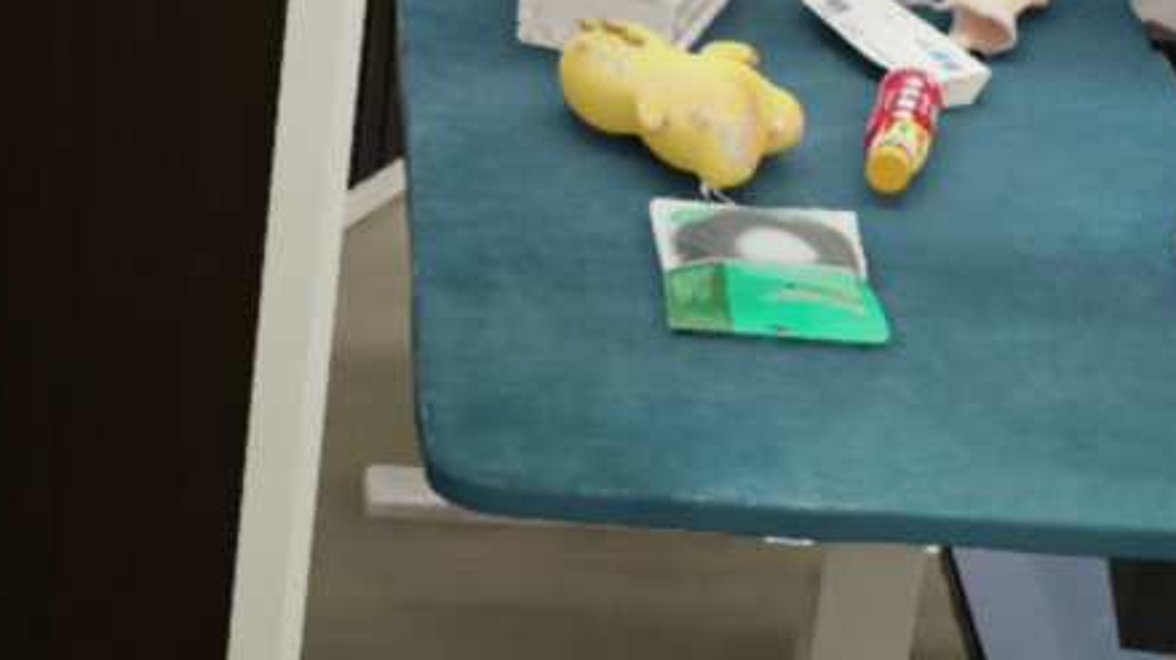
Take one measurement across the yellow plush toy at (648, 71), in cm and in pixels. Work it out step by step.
Physical size ≈ 19.5 cm
Edge pixels: (580, 27), (775, 152)
Size in pixels = sqrt((775 - 580)^2 + (152 - 27)^2) = 232 px
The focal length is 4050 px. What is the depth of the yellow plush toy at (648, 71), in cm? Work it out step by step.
Depth = focal length * physical size / size in pixels = 4050 * 19.5 / 232 = 340.4 cm
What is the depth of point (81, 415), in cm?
238.6
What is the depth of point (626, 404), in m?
2.981
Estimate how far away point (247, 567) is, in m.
2.249
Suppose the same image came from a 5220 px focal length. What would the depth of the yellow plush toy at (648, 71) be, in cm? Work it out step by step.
Depth = focal length * physical size / size in pixels = 5220 * 19.5 / 232 = 438.8 cm
